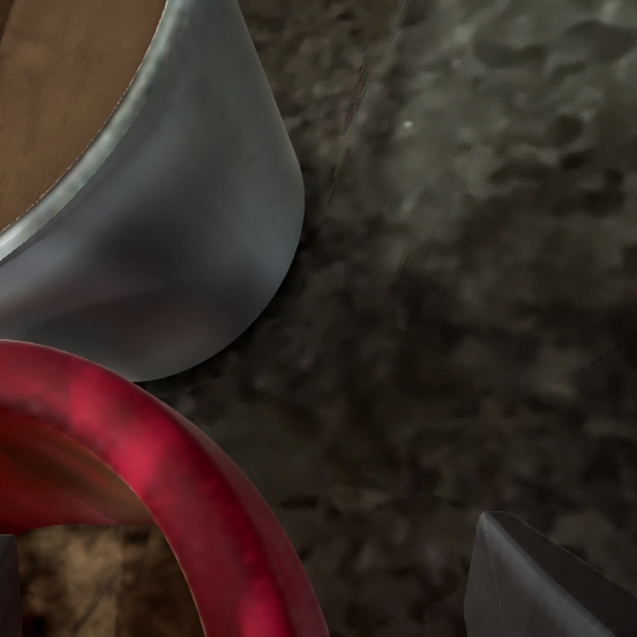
Query: pointing line of jaws within 4 centimeters of point (471,284)
A) No
B) Yes
Result: A)
Query: Robot, is point (428,257) under 50 centimeters from your finger tips?
A) Yes
B) No
Result: A)
Query: Quick one: is point (593,346) leftward of the tool tip?
A) No
B) Yes
Result: A)
Query: How far forward until the jaws are level with point (471,284)?
A) 7 centimeters
B) 34 centimeters
C) 16 centimeters
D) 73 centimeters
Result: C)
Query: How much further along its pointing direction must the tool tip go to reach the level of point (593,346)?
A) 26 centimeters
B) 36 centimeters
C) 18 centimeters
D) 13 centimeters
Result: D)
